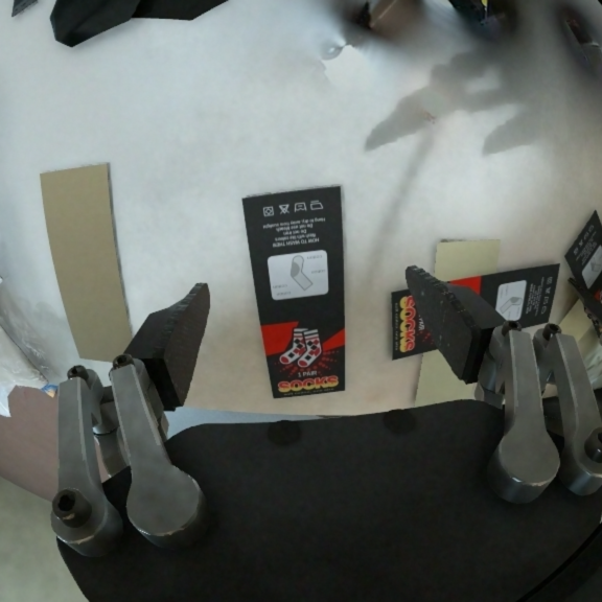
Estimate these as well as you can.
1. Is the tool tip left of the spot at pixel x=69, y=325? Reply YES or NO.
NO
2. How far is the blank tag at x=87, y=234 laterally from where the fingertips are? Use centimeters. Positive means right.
-15.9
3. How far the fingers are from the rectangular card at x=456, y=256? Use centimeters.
15.0
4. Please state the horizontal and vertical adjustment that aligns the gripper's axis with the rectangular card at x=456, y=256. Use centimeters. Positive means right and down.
12.6, 1.3
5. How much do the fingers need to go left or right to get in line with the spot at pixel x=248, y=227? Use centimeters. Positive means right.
-3.3
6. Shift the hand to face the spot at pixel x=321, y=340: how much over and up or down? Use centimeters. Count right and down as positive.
2.3, 8.8
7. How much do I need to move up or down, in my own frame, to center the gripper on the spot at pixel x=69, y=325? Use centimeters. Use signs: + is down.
7.9
